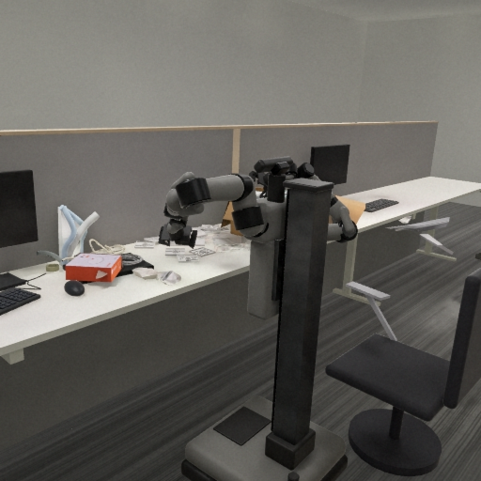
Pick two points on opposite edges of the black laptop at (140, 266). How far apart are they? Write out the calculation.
Physical size: about 14.3 cm
Opposite edges: (119, 271), (152, 264)
Apparent size = sqrt((152 - 119)^2 + (271 - 264)^2) = 34 px
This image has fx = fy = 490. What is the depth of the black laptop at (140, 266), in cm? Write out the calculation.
Depth = focal length * physical size / apparent size = 490 * 14.3 / 34 = 206.1 cm
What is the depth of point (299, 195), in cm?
153.5
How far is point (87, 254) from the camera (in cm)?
193.6
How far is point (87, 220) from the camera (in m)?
1.995
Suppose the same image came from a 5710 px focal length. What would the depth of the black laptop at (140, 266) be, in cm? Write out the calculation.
Depth = focal length * physical size / apparent size = 5710 * 14.3 / 34 = 2401.6 cm
